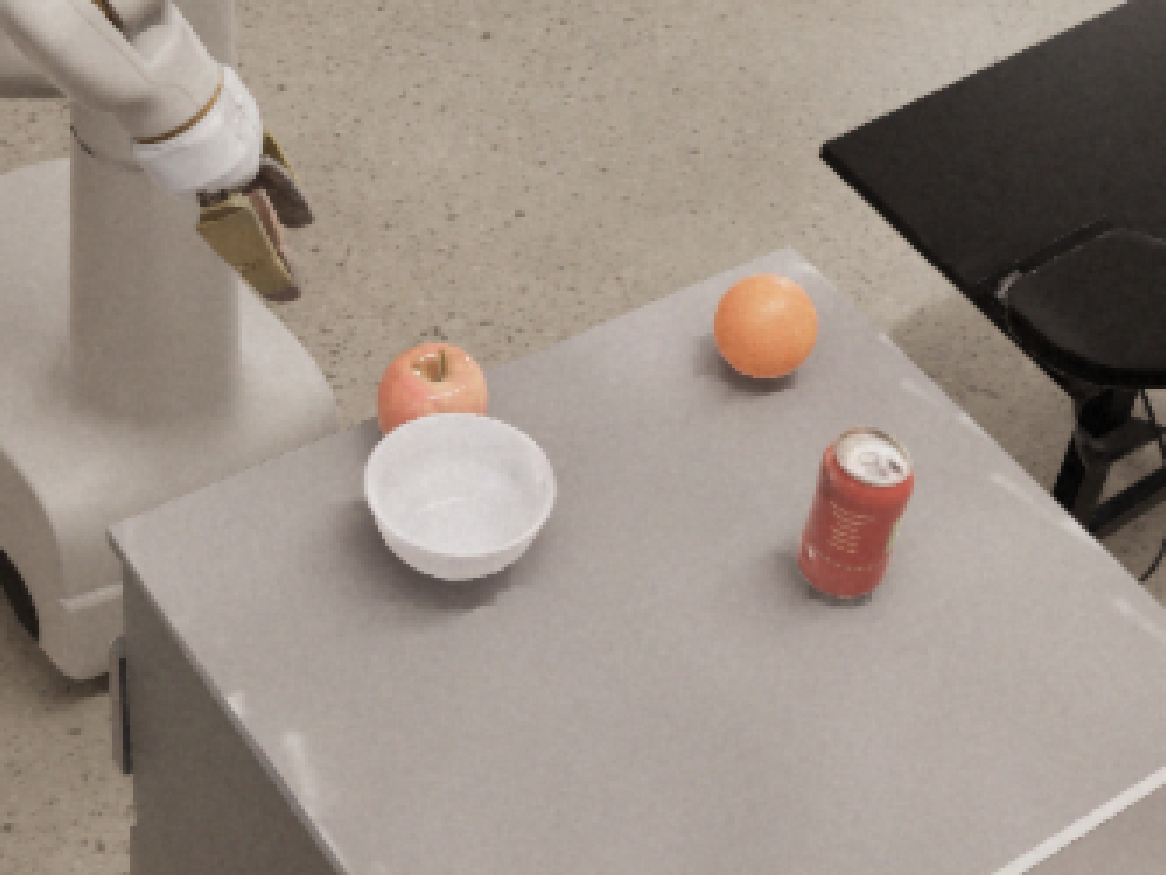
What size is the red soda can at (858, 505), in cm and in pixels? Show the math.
Actual span ~ 12.1 cm
Edge pixels: (833, 594), (880, 430)
Apparent span = sqrt((880 - 833)**2 + (594 - 430)**2) = 171 px
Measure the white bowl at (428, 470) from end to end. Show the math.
Actual span ~ 12.9 cm
Edge pixels: (378, 521), (549, 464)
Apparent span = sqrt((549 - 378)**2 + (521 - 464)**2) = 180 px
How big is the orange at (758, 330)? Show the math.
Actual span ~ 7.7 cm
Edge pixels: (728, 361), (801, 288)
Apparent span = sqrt((801 - 728)**2 + (361 - 288)**2) = 103 px
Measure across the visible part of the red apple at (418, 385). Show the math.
Actual span ~ 7.4 cm
Edge pixels: (378, 393), (482, 374)
Apparent span = sqrt((482 - 378)**2 + (393 - 374)**2) = 106 px
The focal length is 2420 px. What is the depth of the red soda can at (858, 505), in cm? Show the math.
Distance from the camera = focal length * actual span / apparent span = 2420 * 12.1 / 171 = 171.2 cm
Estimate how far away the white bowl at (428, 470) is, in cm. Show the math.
Distance from the camera = focal length * actual span / apparent span = 2420 * 12.9 / 180 = 173.4 cm
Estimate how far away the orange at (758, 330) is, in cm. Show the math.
Distance from the camera = focal length * actual span / apparent span = 2420 * 7.7 / 103 = 180.9 cm
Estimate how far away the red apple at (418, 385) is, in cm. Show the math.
Distance from the camera = focal length * actual span / apparent span = 2420 * 7.4 / 106 = 168.9 cm
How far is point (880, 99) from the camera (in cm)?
354.1
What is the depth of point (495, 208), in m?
3.281
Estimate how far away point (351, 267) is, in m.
3.168
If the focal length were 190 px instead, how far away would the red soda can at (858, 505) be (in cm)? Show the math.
Distance from the camera = focal length * actual span / apparent span = 190 * 12.1 / 171 = 13.4 cm
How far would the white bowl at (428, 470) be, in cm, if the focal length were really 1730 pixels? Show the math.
Distance from the camera = focal length * actual span / apparent span = 1730 * 12.9 / 180 = 124.0 cm
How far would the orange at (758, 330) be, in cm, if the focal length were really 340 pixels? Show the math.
Distance from the camera = focal length * actual span / apparent span = 340 * 7.7 / 103 = 25.4 cm
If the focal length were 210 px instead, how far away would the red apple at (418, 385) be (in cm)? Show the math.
Distance from the camera = focal length * actual span / apparent span = 210 * 7.4 / 106 = 14.7 cm
